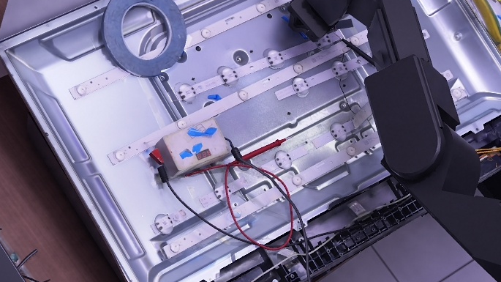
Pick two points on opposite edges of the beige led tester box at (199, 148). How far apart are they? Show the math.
True span ~ 10.8 cm
Edges: (158, 164), (228, 138)
Span in pixels = sqrt((228 - 158)**2 + (164 - 138)**2) = 75 px
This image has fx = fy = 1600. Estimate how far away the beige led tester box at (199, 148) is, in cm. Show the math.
Depth = focal length * true span / span in pixels = 1600 * 10.8 / 75 = 230.4 cm
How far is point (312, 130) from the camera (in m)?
2.344
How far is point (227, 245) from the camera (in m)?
2.210
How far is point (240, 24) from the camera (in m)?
2.367
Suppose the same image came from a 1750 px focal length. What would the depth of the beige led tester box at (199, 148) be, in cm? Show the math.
Depth = focal length * true span / span in pixels = 1750 * 10.8 / 75 = 252.0 cm
